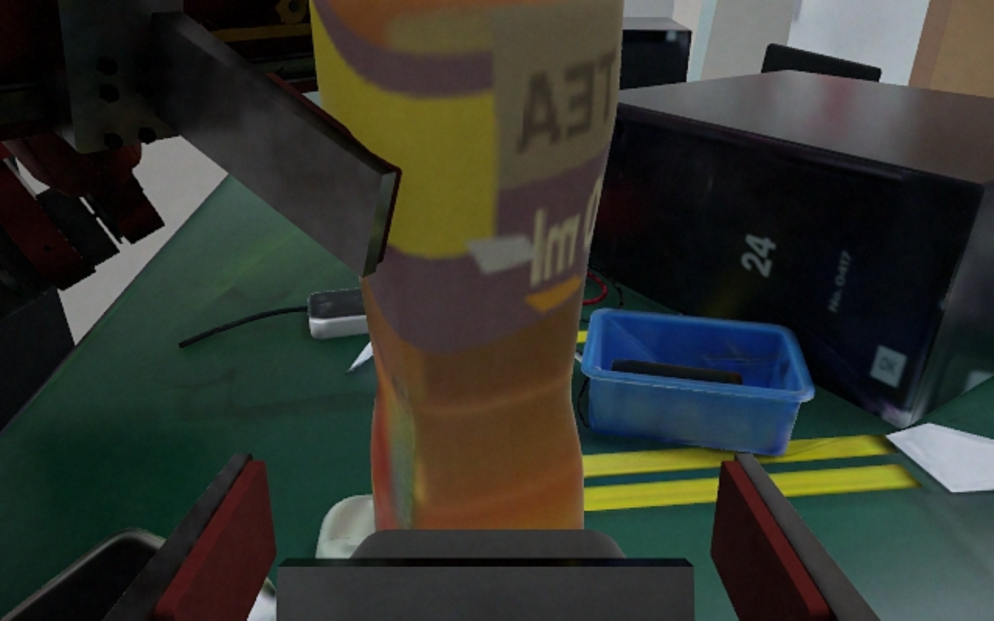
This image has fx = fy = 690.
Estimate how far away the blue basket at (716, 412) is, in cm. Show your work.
Actual span ≈ 14.7 cm
Edges: (580, 365), (813, 394)
Span in the image = √((813 − 580)² + (394 − 365)²) = 235 px
Distance = focal length × actual span ÷ span in the image = 690 × 14.7 ÷ 235 = 43.2 cm
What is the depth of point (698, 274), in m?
0.612
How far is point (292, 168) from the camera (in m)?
0.141
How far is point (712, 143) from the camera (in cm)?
56.3
